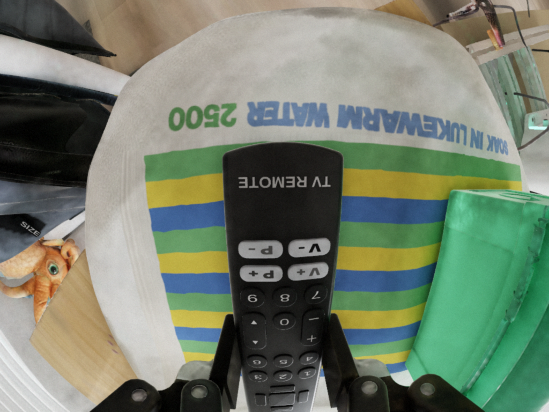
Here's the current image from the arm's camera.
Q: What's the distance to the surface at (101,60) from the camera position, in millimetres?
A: About 881mm from the camera.
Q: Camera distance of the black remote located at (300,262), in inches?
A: Depth: 3.0in.
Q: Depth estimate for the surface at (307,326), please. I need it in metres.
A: I'd say 0.082m.
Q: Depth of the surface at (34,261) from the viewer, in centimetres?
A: It's 49.4cm away.
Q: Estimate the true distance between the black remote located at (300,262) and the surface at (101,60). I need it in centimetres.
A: Roughly 146.2cm.
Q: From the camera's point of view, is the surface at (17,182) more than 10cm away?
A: yep
